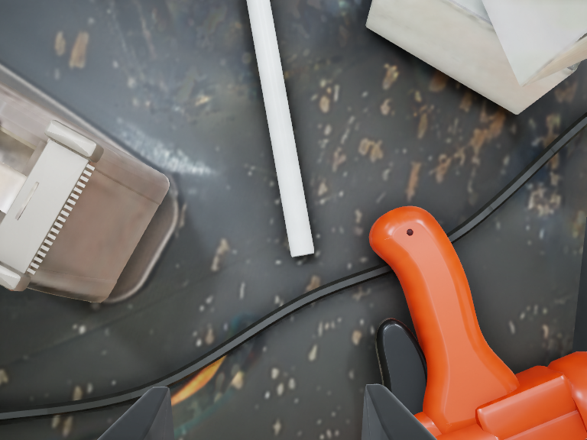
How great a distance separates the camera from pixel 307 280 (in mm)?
304

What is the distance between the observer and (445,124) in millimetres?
312

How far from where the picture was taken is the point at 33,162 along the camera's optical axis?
0.236m

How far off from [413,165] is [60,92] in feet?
0.536

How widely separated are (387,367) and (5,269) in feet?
0.502

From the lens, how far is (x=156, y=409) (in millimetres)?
99

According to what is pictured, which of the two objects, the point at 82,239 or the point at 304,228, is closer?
the point at 82,239

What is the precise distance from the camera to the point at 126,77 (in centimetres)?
31.2

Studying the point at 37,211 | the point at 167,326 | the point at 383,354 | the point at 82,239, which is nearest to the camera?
the point at 37,211

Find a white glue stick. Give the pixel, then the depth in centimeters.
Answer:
[277, 93], 30.1 centimeters

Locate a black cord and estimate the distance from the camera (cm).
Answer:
[305, 299], 29.8 cm

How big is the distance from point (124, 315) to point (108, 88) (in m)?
0.103

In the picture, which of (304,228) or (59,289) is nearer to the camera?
(59,289)

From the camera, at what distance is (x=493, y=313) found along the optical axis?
0.997ft

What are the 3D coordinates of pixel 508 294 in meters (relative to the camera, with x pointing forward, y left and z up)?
(0.305, -0.096, -0.033)

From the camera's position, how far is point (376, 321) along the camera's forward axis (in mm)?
303

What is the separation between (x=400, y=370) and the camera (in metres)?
0.280

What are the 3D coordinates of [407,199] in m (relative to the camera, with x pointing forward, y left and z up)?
(0.308, -0.052, 0.009)

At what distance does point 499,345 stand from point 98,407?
0.177 m
